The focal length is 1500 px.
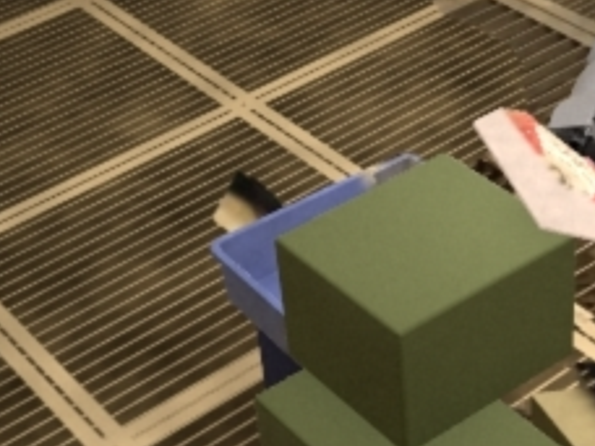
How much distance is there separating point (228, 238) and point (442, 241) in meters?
0.708

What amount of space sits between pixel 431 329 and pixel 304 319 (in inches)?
10.92

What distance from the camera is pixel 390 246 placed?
2332mm

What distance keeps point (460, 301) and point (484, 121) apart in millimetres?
473

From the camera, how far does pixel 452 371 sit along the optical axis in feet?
7.483

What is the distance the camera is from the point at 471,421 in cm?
236.3

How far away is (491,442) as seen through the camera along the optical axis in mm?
2322

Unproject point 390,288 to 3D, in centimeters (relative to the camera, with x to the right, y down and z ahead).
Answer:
(13.9, 9.8, 224.9)

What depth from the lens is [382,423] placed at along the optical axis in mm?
2330

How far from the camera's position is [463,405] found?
233.7 centimetres

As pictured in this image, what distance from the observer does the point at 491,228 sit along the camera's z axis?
7.693 feet

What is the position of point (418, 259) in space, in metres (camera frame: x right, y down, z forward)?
(0.186, 0.056, 2.298)

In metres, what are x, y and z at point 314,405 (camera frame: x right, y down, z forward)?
(0.028, 0.295, 2.426)

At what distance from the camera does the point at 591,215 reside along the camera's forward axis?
2338mm

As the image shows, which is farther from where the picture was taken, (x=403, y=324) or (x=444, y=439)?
(x=444, y=439)

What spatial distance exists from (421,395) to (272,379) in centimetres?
82.2

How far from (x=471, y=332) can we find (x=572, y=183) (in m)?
0.324

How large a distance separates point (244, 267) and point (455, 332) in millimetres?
832

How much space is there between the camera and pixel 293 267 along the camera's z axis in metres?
2.359
